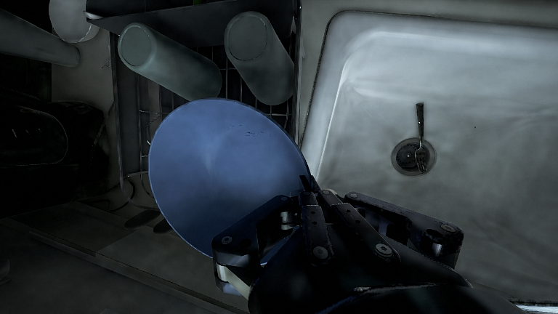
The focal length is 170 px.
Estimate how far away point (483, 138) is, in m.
0.452
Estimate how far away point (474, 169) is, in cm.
46.3
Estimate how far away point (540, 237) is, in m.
0.377
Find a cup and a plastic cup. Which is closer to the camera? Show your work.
Cup: at (256, 39), depth ≈ 17.7 cm
Plastic cup: at (150, 49), depth ≈ 20.2 cm
Depths: 17.7 < 20.2
Closer: cup
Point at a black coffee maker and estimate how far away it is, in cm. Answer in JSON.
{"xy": [65, 175], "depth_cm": 38.2}
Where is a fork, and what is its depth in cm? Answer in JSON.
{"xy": [419, 106], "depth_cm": 46.5}
